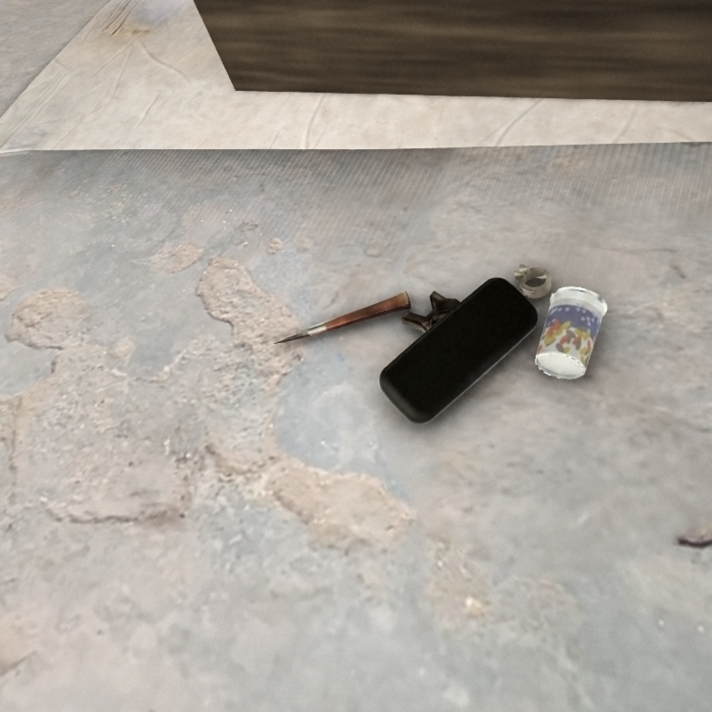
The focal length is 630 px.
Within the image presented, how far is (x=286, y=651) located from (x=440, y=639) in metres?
0.09

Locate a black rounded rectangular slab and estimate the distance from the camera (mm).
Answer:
(512, 317), 413 mm

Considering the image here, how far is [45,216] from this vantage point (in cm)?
67.0

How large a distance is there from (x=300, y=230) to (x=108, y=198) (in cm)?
24.3

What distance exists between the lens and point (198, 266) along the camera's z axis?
0.56 metres

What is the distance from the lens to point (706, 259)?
0.42 meters

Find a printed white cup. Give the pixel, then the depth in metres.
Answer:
(562, 325), 0.383 metres

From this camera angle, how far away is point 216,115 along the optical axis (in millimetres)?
690

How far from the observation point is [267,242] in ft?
1.80

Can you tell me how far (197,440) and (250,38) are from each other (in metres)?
0.43

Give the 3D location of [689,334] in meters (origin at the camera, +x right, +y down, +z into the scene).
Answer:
(0.208, -0.014, 0.394)

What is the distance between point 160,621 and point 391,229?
332 millimetres

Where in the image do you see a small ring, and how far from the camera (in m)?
[541, 290], 0.433 m

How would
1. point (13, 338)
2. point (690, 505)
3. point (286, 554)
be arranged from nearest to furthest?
point (690, 505) → point (286, 554) → point (13, 338)

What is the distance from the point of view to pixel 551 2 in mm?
488

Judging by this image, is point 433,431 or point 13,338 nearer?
point 433,431

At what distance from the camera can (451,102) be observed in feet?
1.94

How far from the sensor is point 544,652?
0.32m

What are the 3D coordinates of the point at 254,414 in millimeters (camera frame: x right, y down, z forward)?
(-72, 42, 448)
